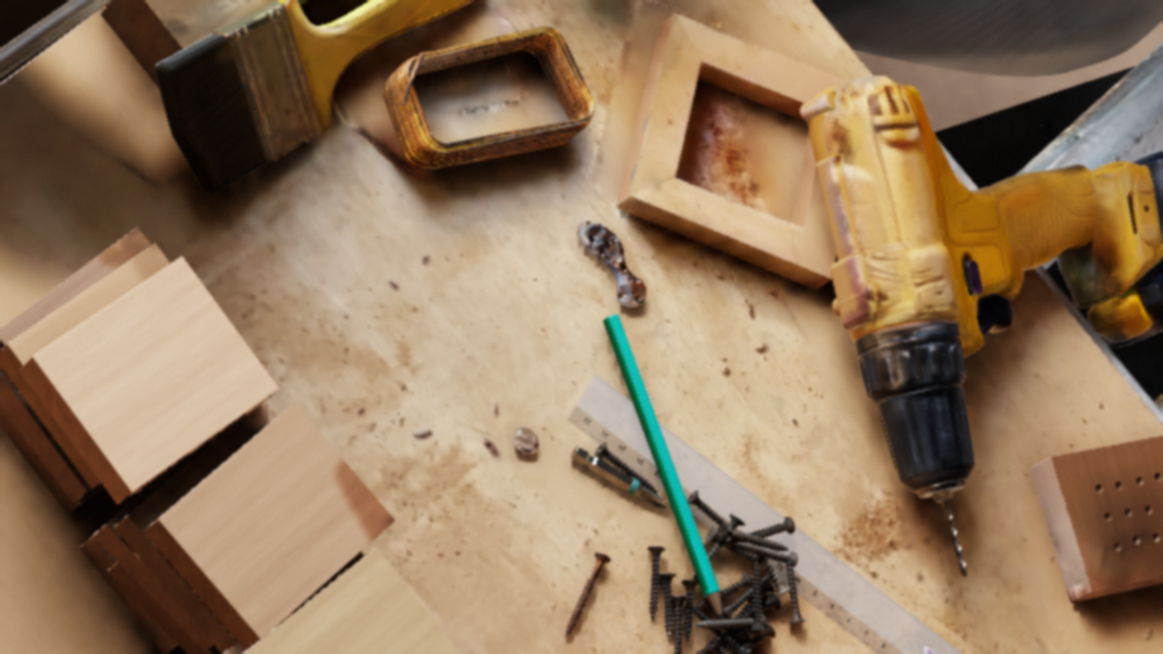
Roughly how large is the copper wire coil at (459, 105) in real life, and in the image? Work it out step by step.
Physical size ≈ 9.1 cm
Edges: (392, 121), (582, 78)
Apparent size = √((582 - 392)² + (121 - 78)²) = 195 px
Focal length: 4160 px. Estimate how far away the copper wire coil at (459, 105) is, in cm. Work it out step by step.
Distance = focal length × physical size / apparent size = 4160 × 9.1 / 195 = 194.1 cm
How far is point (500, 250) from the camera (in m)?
1.855
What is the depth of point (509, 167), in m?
1.870
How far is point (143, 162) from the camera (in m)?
1.794
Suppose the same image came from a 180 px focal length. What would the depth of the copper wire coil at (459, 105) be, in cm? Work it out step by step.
Distance = focal length × physical size / apparent size = 180 × 9.1 / 195 = 8.4 cm
